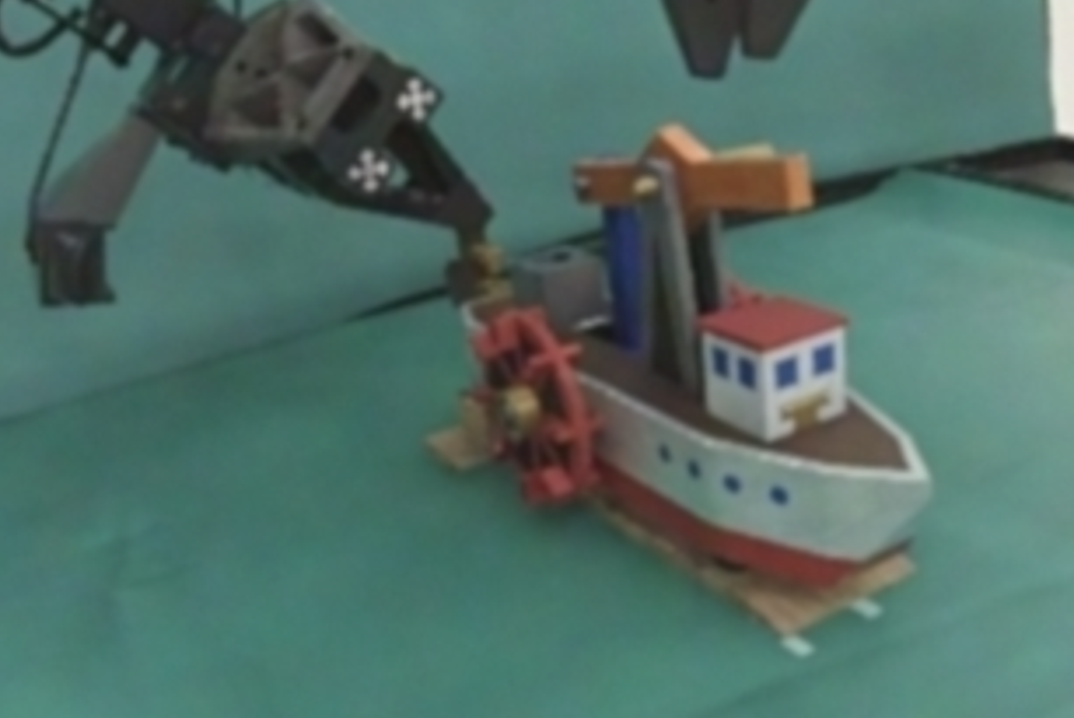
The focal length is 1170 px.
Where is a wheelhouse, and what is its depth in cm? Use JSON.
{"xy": [809, 359], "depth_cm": 32.5}
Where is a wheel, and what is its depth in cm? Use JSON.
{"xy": [554, 397], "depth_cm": 37.7}
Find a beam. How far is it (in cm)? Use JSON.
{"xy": [785, 180], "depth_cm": 29.7}
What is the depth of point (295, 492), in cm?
44.9
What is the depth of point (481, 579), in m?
0.375
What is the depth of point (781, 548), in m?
0.325
